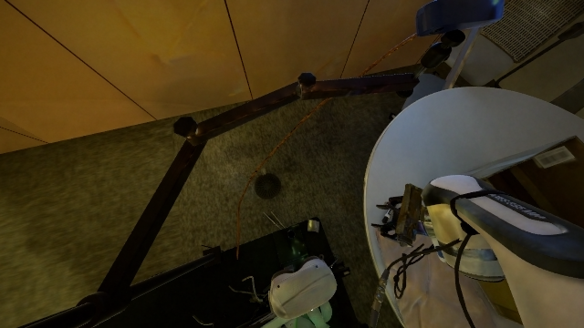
**Question:** i need the depth for the spot at pixel (262, 72)
Use millimeters.
**Answer:** 1457 millimeters

**Question:** Depth to the headset at (304, 290), please. Use millimeters.
**Answer:** 420 millimeters

**Question:** whats closer to the camera the spot at pixel (182, 127) or the spot at pixel (176, 292)
**Answer:** the spot at pixel (182, 127)

**Question:** At what distance from the camera does the spot at pixel (19, 31) appear? Use millimeters.
**Answer:** 846 millimeters

**Question:** Distance of the spot at pixel (209, 87) from the lens? Use millimeters.
**Answer:** 1453 millimeters

**Question:** closer to camera: the spot at pixel (140, 310) or the spot at pixel (150, 141)?
**Answer:** the spot at pixel (140, 310)

